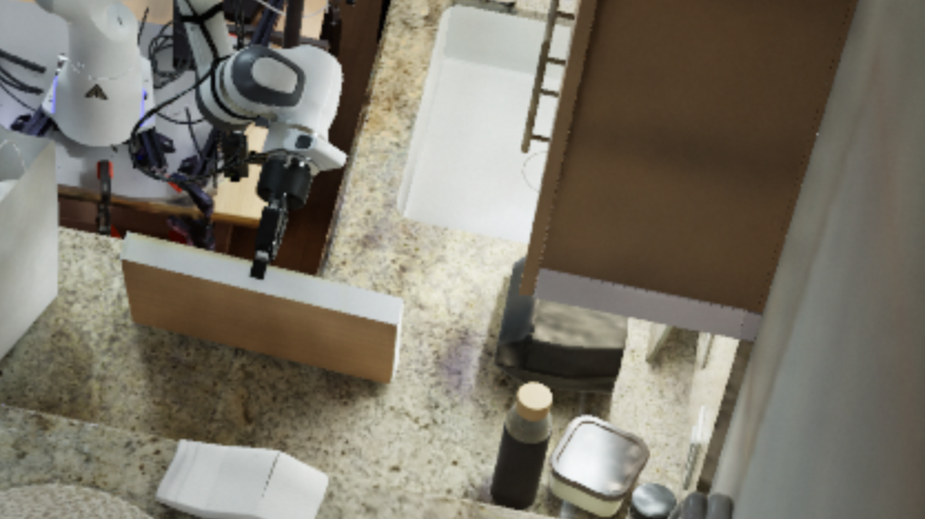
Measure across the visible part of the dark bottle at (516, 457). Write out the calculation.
Actual span ≈ 7.0 cm
Edge pixels: (497, 453), (543, 464)
Span in the image = √((543 - 497)² + (464 - 453)²) = 47 px
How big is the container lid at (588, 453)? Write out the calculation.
Actual span ≈ 13.1 cm
Edge pixels: (559, 440), (638, 477)
Span in the image = √((638 - 559)² + (477 - 440)²) = 87 px
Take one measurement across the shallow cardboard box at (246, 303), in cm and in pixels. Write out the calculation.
Actual span ≈ 41.6 cm
Edge pixels: (122, 274), (399, 341)
Span in the image = √((399 - 122)² + (341 - 274)²) = 285 px
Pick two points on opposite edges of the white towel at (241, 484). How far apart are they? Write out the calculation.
Actual span ≈ 22.2 cm
Edge pixels: (172, 461), (316, 510)
Span in the image = √((316 - 172)² + (510 - 461)²) = 152 px
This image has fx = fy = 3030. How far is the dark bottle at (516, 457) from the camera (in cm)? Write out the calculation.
Distance = focal length · actual span / span in the image = 3030 · 7.0 / 47 = 451.3 cm
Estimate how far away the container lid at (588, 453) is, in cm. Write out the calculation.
Distance = focal length · actual span / span in the image = 3030 · 13.1 / 87 = 456.2 cm
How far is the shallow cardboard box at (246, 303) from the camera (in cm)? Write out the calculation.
Distance = focal length · actual span / span in the image = 3030 · 41.6 / 285 = 442.3 cm
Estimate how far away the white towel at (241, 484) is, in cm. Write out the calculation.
Distance = focal length · actual span / span in the image = 3030 · 22.2 / 152 = 442.5 cm
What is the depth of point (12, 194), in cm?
436.5
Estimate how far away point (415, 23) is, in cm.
519.8
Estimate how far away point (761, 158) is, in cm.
377.4
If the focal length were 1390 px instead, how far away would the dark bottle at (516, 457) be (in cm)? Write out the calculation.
Distance = focal length · actual span / span in the image = 1390 · 7.0 / 47 = 207.0 cm
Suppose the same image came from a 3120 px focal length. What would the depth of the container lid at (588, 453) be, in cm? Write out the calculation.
Distance = focal length · actual span / span in the image = 3120 · 13.1 / 87 = 469.8 cm
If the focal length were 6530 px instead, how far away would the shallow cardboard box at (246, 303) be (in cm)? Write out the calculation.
Distance = focal length · actual span / span in the image = 6530 · 41.6 / 285 = 953.2 cm
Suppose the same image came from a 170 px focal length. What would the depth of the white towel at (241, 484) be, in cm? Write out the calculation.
Distance = focal length · actual span / span in the image = 170 · 22.2 / 152 = 24.8 cm
